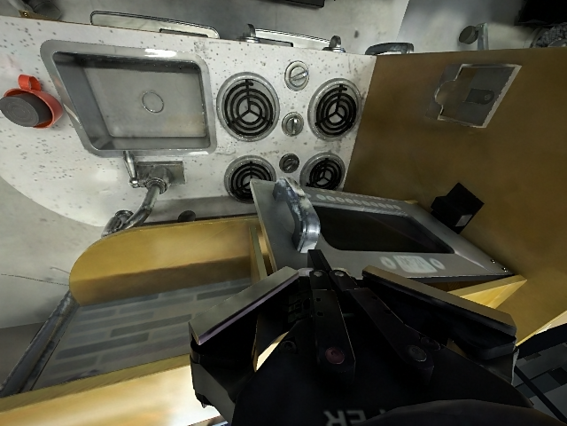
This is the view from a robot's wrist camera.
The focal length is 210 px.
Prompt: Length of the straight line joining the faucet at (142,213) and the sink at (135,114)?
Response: about 0.265 m

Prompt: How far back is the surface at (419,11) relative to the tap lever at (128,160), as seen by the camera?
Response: about 0.493 m

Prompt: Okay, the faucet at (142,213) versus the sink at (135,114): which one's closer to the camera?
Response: the faucet

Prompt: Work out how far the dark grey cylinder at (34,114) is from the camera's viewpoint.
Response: about 0.323 m

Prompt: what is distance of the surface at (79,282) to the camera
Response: about 0.299 m

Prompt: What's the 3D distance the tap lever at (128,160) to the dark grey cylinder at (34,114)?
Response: about 0.128 m

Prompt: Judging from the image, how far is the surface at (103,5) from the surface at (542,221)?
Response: about 1.194 m

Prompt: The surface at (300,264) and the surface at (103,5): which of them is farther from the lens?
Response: the surface at (103,5)

